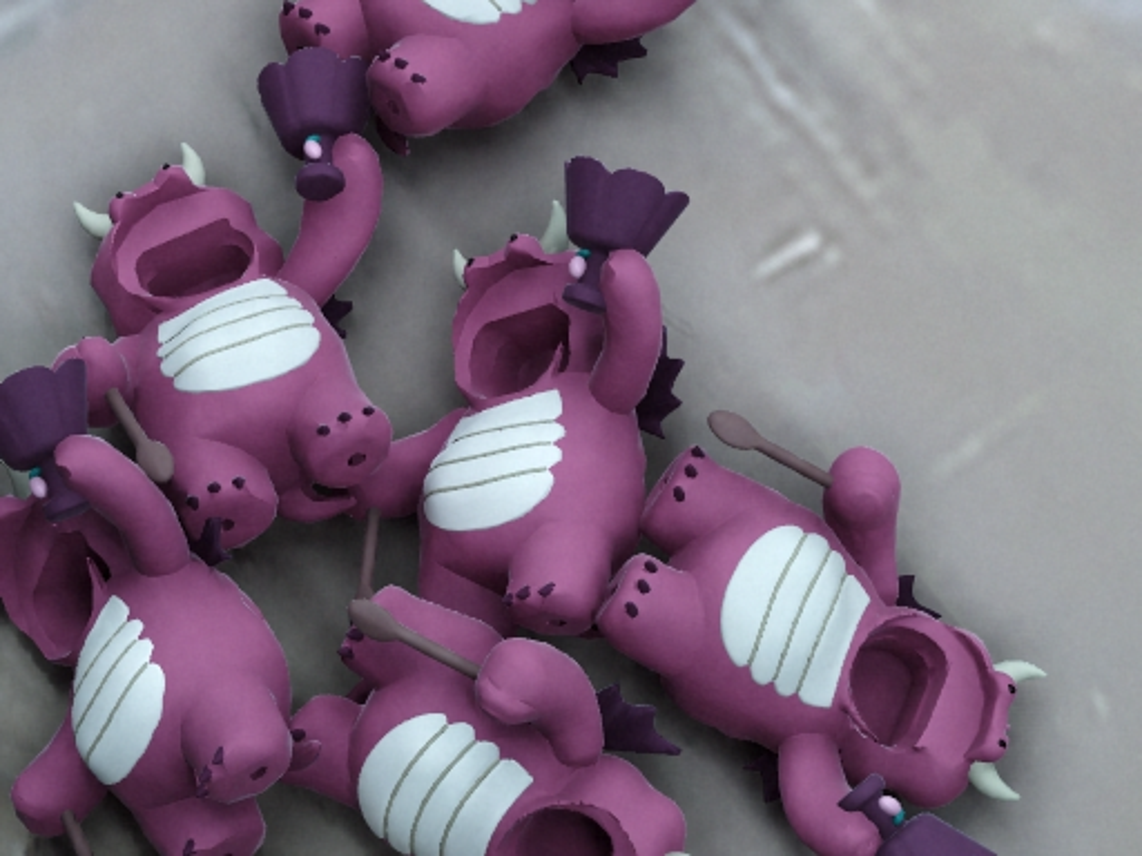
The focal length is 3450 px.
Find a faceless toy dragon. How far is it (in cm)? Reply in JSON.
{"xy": [529, 718], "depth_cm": 58.2}
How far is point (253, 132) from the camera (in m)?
0.667
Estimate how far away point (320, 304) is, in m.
0.638
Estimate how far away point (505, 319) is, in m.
0.632
